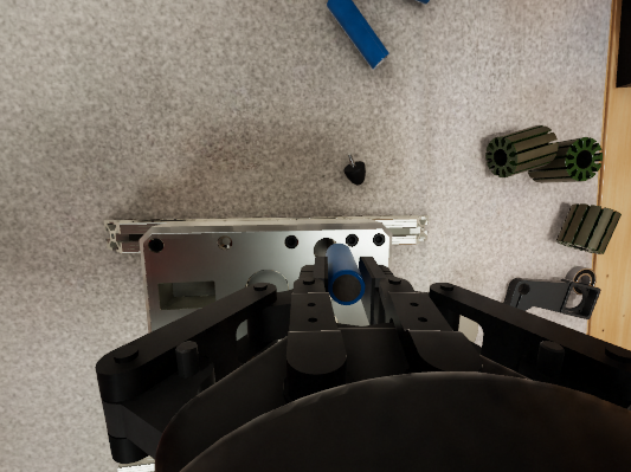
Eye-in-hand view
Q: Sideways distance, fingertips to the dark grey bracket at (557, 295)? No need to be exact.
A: Right: 24 centimetres
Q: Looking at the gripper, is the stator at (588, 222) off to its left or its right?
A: Right
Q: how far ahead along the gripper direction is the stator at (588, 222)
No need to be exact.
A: 13 centimetres
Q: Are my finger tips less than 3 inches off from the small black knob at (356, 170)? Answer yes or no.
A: No
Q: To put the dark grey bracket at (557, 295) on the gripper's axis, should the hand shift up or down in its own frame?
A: Down
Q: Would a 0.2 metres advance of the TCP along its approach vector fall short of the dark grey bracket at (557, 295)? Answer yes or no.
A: No
